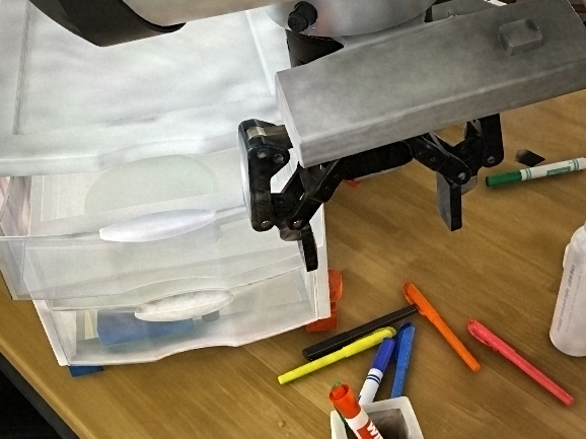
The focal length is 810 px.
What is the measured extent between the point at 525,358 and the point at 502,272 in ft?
0.41

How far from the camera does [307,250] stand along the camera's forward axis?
485mm

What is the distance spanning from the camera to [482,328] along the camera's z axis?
0.84 meters

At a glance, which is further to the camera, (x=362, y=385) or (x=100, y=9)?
(x=362, y=385)

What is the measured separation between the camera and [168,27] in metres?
0.29

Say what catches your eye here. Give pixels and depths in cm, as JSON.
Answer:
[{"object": "yellow marker", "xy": [294, 372], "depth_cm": 82.1}, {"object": "orange marker", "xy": [461, 351], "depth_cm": 82.8}]

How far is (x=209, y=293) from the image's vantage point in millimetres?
742

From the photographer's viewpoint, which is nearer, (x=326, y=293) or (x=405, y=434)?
(x=405, y=434)

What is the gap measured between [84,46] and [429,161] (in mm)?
422

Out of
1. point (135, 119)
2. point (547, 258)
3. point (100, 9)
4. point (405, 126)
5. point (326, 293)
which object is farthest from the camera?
point (547, 258)

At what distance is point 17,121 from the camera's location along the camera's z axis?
0.67 metres

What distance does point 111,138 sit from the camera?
633 millimetres

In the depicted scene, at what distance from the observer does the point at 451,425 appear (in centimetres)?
77.4

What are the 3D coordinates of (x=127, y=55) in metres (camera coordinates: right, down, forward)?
(-0.150, -0.149, 0.736)

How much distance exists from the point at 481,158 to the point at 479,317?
434mm

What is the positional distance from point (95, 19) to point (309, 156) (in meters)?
0.11

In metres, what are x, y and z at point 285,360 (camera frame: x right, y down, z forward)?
(-0.008, 0.147, 0.846)

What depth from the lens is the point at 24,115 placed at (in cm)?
67.4
